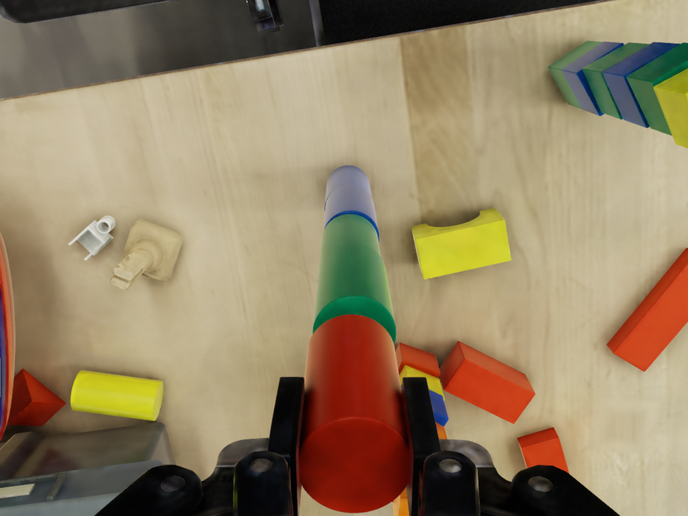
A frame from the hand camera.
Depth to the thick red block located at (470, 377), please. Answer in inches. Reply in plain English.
In this image, the depth of the thick red block located at (470, 377) is roughly 18.9 in.
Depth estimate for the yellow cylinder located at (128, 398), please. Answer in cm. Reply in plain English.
From the viewpoint of this photo, the yellow cylinder located at (128, 398) is 48.6 cm away.
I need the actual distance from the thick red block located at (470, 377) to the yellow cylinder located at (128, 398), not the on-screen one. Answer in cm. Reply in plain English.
As the crow flies, the thick red block located at (470, 377) to the yellow cylinder located at (128, 398) is 24.6 cm.
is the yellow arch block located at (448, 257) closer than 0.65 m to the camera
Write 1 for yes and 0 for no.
1
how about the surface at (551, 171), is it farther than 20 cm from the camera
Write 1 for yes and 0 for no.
1
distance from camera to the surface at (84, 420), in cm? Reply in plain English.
Measured from the camera, the surface at (84, 420) is 52.5 cm away.
